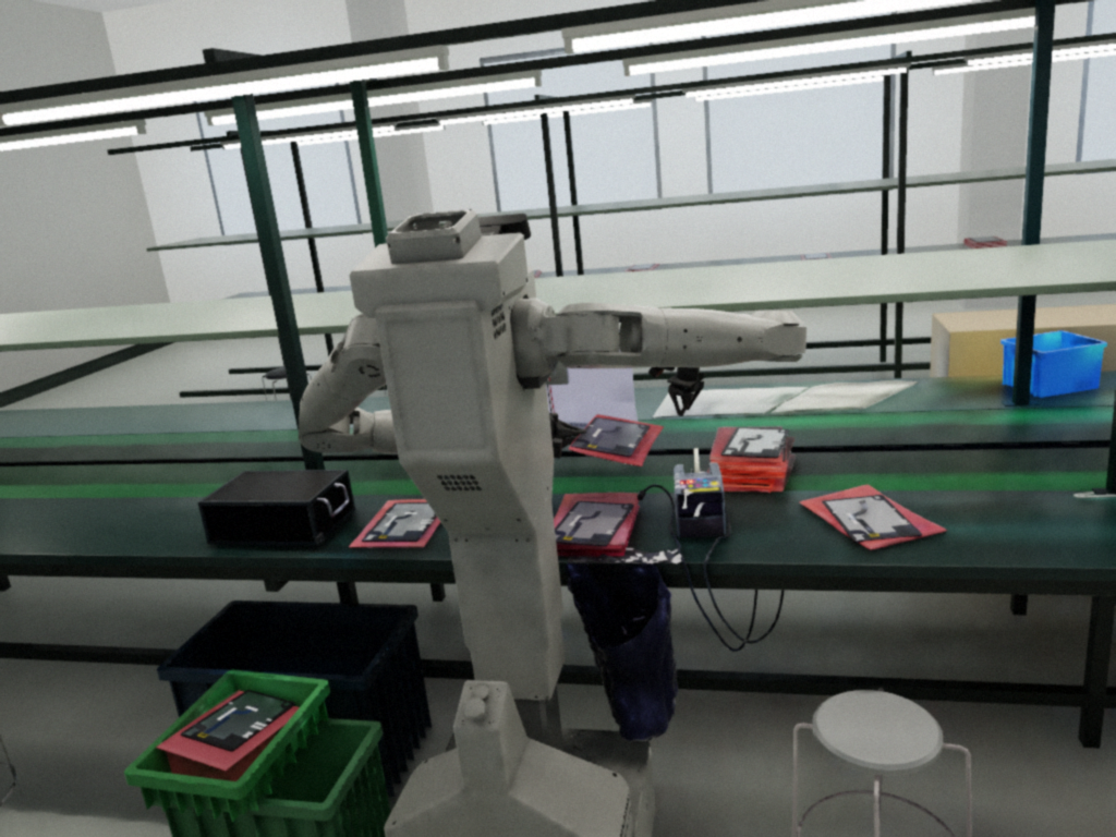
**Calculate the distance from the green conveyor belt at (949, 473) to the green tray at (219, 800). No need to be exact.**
1.9 metres

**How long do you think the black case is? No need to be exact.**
0.4 metres

